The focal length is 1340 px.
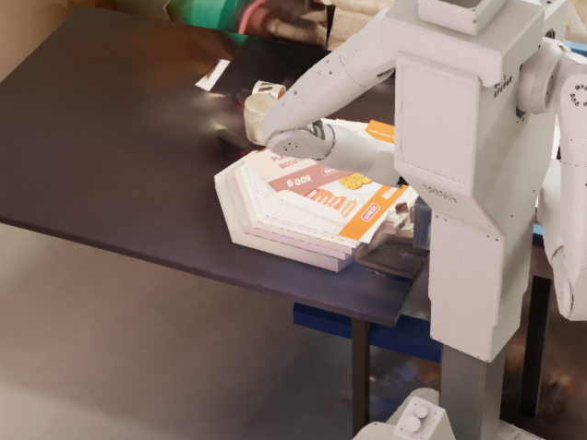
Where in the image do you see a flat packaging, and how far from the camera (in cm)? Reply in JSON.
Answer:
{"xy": [321, 208], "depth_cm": 363.0}

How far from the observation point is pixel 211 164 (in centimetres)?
403.0

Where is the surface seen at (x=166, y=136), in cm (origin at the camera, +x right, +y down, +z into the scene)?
(-39.2, -25.9, 415.4)

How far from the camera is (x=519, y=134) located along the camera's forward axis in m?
2.754

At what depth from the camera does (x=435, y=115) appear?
259.9 centimetres

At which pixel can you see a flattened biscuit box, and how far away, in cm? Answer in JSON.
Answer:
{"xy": [354, 193], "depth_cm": 368.2}

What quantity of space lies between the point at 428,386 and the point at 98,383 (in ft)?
3.319

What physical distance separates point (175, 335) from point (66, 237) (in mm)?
636

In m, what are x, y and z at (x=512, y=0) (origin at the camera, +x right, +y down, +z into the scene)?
(0.413, -0.414, 2.534)

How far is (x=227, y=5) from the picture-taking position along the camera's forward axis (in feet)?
16.016

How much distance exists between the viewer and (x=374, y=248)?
369.6 cm

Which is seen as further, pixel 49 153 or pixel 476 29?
pixel 49 153

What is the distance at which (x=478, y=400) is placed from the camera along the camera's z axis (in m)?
3.268

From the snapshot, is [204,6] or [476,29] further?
[204,6]

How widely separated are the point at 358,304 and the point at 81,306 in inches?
48.83

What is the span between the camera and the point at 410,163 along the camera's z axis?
270.8cm

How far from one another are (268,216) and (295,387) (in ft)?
2.291

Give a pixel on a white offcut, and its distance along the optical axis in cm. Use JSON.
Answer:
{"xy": [212, 78], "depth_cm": 439.2}

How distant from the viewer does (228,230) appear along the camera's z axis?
3.784m

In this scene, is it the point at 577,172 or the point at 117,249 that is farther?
the point at 117,249
